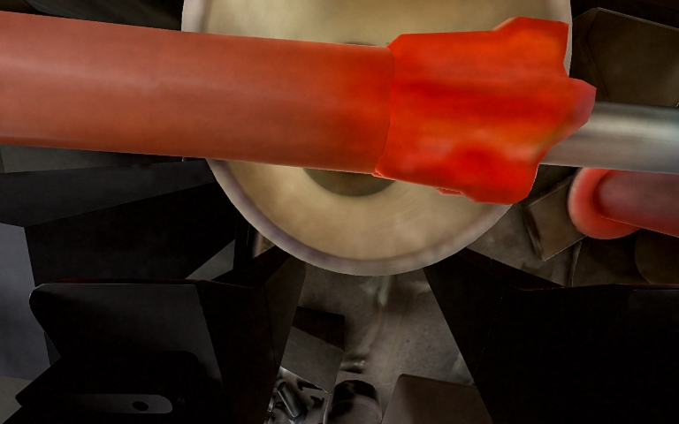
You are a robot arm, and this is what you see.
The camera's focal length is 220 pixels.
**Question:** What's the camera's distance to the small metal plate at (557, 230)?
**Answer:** 13.2 cm

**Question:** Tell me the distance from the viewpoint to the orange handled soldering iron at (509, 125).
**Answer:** 2.7 cm

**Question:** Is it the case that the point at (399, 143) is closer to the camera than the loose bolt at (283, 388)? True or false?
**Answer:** true

